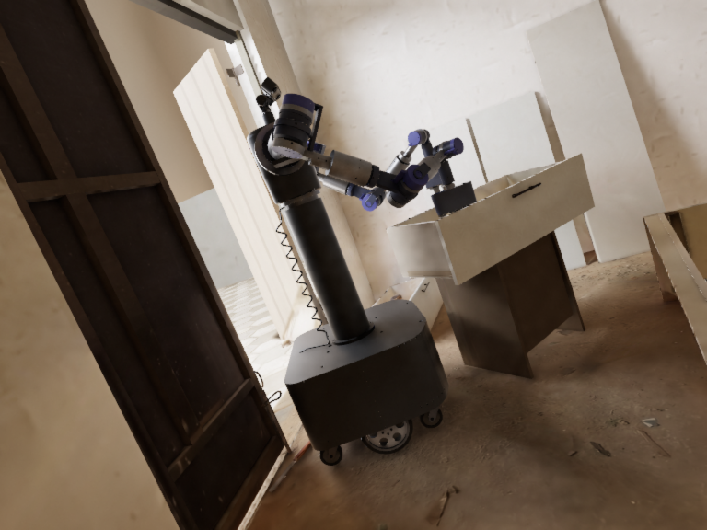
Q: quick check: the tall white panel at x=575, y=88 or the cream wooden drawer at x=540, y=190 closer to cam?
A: the cream wooden drawer
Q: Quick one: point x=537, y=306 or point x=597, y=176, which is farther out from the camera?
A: point x=597, y=176
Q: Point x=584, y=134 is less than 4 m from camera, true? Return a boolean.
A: true
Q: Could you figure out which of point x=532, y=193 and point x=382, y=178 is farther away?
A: point x=532, y=193
